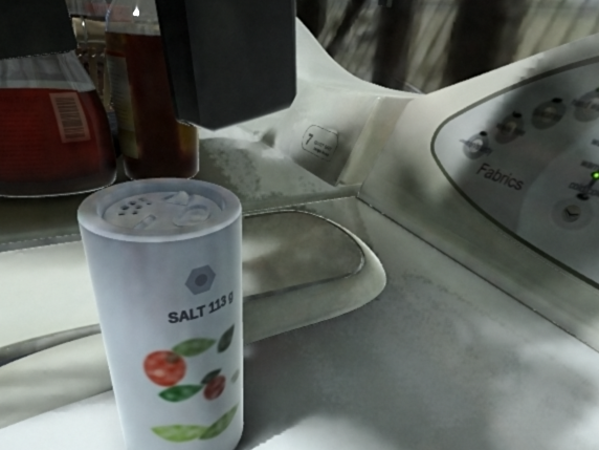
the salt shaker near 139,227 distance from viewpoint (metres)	0.108
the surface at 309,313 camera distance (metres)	0.216
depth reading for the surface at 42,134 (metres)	0.328
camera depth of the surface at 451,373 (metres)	0.187
